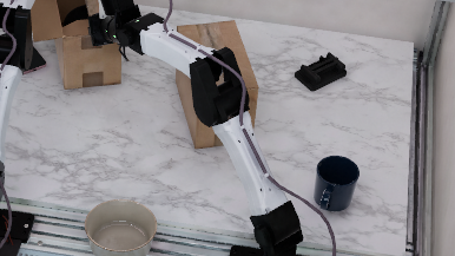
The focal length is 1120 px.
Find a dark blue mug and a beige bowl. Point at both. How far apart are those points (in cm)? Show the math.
Dark blue mug: at (340, 185), depth: about 231.5 cm
Beige bowl: at (124, 224), depth: about 232.1 cm
Offset across the image: about 45.4 cm
Depth offset = 232.1 - 231.5 = 0.6 cm
Straight-line distance = sqrt(offset across the image^2 + depth offset^2) = sqrt(45.4^2 + 0.6^2) = 45.4 cm
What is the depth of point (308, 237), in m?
2.331
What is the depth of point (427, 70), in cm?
279.2
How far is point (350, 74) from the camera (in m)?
2.687
